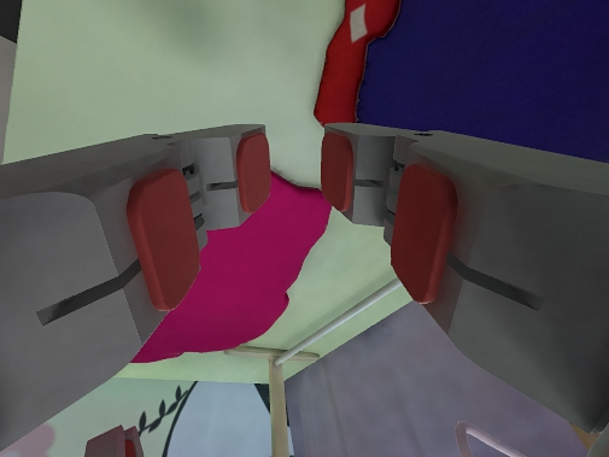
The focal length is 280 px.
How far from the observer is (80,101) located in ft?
0.66

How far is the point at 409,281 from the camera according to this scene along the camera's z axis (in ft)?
0.23

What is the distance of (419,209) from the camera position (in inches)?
2.43

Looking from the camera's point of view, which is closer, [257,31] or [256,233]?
[257,31]

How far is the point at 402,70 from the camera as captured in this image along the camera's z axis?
20.2 cm

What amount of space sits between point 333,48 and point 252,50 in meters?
0.06

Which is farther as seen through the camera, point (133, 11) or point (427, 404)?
point (427, 404)

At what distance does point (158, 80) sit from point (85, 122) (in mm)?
71

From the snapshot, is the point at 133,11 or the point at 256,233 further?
the point at 256,233

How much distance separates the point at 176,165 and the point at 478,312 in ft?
0.24

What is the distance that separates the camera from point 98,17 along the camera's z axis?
0.558ft

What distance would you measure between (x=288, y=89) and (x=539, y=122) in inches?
9.37

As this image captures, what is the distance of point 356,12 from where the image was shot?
0.607ft

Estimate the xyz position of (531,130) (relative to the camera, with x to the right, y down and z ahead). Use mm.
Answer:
(218, -94, 265)

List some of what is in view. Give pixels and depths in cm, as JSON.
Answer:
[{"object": "red cloth", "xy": [353, 30], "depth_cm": 19.2}]

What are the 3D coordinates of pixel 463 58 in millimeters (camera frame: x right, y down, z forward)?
(118, -127, 203)

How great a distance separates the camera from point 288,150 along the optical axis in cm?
26.4

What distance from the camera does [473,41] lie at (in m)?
0.20
